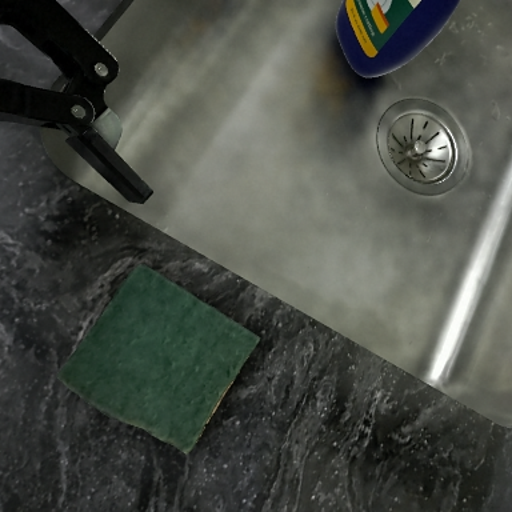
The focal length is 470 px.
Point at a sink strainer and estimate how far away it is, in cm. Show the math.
Location: (430, 163)
Edge pixels: (420, 113), (420, 181)
Span in the image = 181 - 113 = 68 px
Physical span: about 8.2 cm
Distance = focal length * physical span / span in the image = 470 * 8.2 / 68 = 56.7 cm
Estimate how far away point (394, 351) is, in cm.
46.7
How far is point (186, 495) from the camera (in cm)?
25.6
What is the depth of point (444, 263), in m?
0.504
